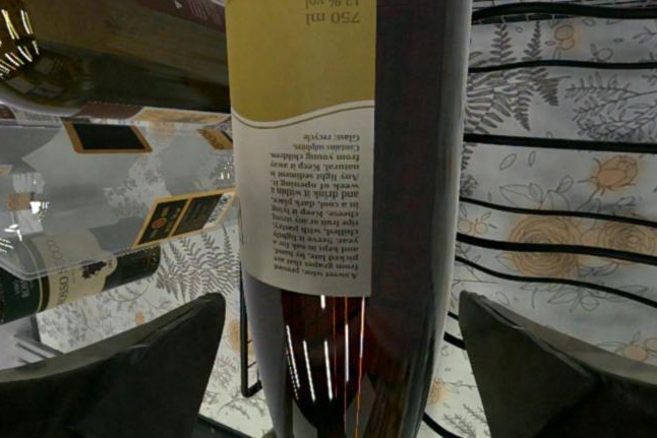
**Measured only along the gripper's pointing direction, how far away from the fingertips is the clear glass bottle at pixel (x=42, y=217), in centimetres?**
3.7 cm.

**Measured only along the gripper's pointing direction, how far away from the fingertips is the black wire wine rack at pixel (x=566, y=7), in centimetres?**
5.1 cm.

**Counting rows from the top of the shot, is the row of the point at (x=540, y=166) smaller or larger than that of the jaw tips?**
Smaller.

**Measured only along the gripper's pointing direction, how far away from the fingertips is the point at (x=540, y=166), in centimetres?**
10.9 cm.

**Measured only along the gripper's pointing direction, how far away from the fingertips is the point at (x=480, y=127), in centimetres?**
13.7 cm.

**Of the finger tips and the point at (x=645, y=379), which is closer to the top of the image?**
The finger tips.

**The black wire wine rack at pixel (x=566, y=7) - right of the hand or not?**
Yep.

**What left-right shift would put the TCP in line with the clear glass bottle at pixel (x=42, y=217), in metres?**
0.133 m to the left.

